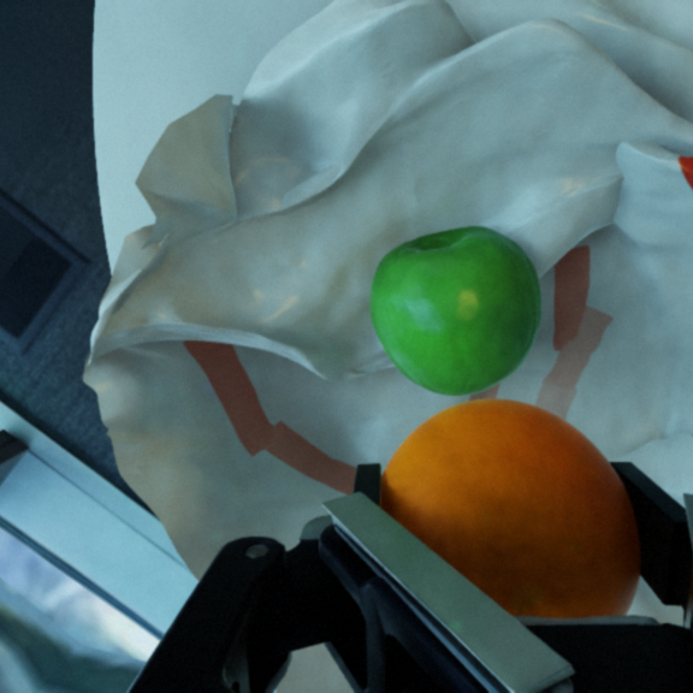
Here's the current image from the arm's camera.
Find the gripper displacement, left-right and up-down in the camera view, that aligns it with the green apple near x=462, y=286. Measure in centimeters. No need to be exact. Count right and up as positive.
(+0, +6)
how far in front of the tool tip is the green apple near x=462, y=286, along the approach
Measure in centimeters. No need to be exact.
6
